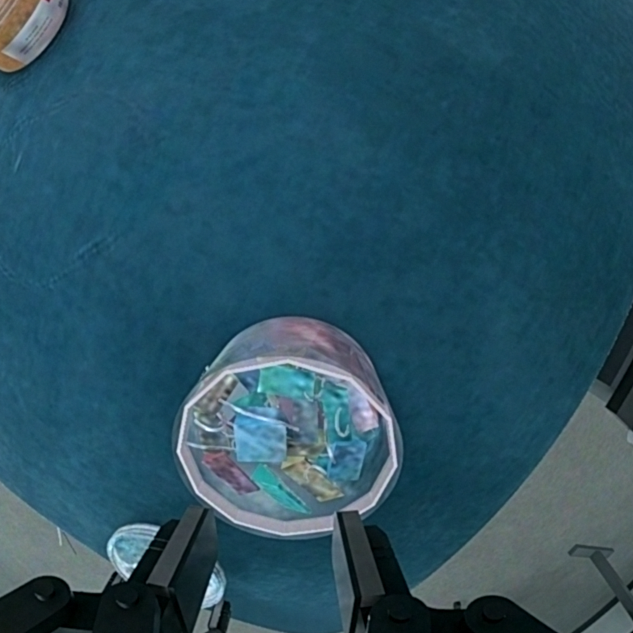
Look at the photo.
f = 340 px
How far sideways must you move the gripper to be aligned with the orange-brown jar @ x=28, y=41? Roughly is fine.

7 in to the left.

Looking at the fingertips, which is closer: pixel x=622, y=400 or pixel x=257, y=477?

Pixel x=257, y=477.

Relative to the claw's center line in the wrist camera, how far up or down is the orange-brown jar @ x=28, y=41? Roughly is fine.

10 in up.

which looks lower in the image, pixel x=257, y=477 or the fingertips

The fingertips.

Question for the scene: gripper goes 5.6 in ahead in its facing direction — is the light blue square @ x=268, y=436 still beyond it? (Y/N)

N.

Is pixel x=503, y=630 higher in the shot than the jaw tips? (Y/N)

N.

